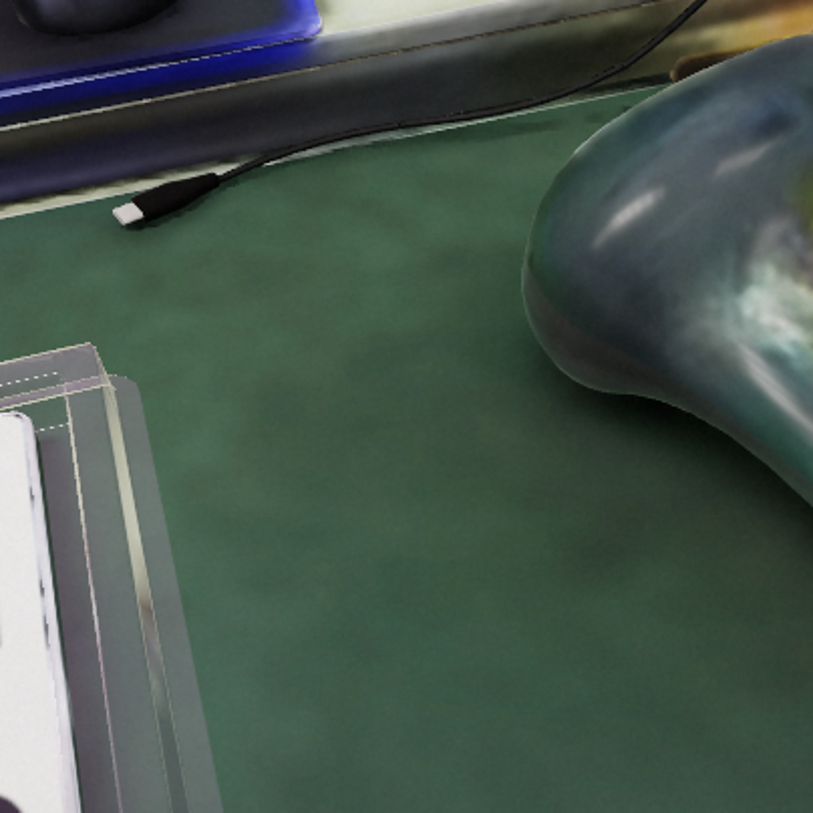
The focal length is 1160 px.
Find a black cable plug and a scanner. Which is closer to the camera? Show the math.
Black cable plug: pixel (180, 196), depth ≈ 36.4 cm
Scanner: pixel (769, 282), depth ≈ 23.9 cm
Comparison: 23.9 < 36.4
Closer to the camera: scanner
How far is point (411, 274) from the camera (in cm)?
33.2
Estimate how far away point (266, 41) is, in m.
0.354
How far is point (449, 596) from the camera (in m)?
0.253
